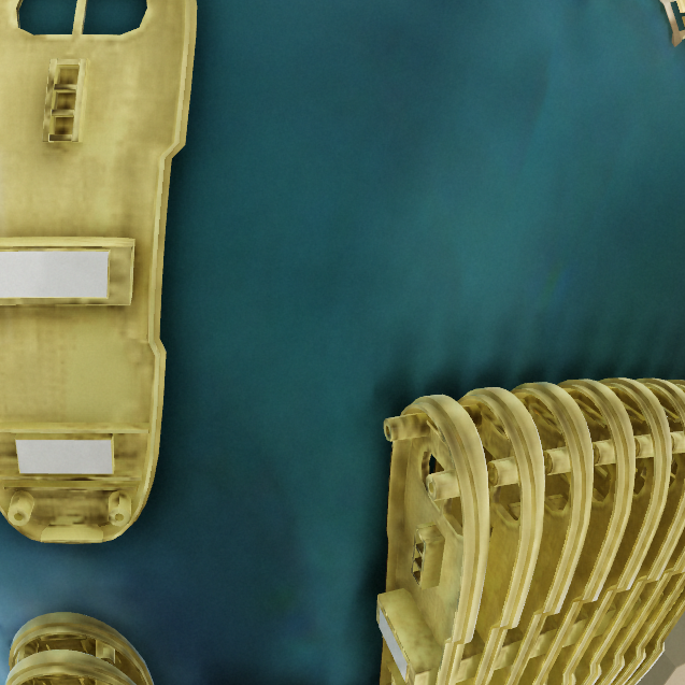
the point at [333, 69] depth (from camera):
7.6 cm
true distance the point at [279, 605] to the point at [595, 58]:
12.5 cm
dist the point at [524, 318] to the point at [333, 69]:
5.5 cm
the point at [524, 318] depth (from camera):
10.1 cm
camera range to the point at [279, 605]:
10.8 cm
